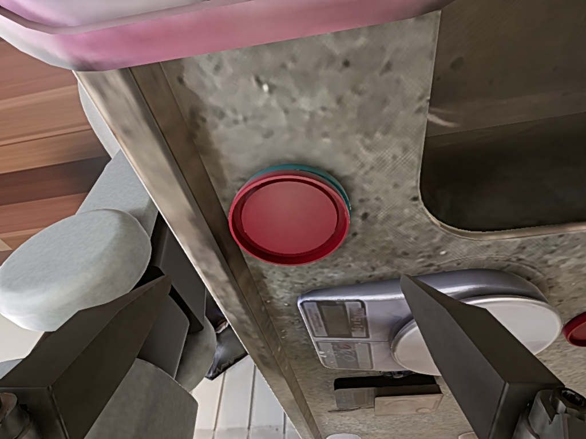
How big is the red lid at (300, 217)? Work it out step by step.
Physical size ≈ 8.2 cm
Edges: (228, 217), (349, 217)
Size in the image = 349 - 228 = 121 px
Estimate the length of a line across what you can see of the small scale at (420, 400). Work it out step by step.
Physical size ≈ 14.5 cm
Edges: (335, 398), (442, 392)
Size in the image = √((442 - 335)² + (398 - 392)²) = 107 px
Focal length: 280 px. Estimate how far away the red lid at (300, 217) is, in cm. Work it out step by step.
Distance from the camera = focal length · physical size / size in the image = 280 · 8.2 / 121 = 19.0 cm
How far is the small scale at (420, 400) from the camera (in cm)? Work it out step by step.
Distance from the camera = focal length · physical size / size in the image = 280 · 14.5 / 107 = 37.9 cm
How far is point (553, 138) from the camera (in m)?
0.322
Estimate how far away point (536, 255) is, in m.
0.236
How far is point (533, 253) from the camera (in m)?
0.235
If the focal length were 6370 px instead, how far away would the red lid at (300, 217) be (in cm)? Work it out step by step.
Distance from the camera = focal length · physical size / size in the image = 6370 · 8.2 / 121 = 431.7 cm
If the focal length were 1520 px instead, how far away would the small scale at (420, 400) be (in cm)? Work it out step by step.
Distance from the camera = focal length · physical size / size in the image = 1520 · 14.5 / 107 = 206.0 cm
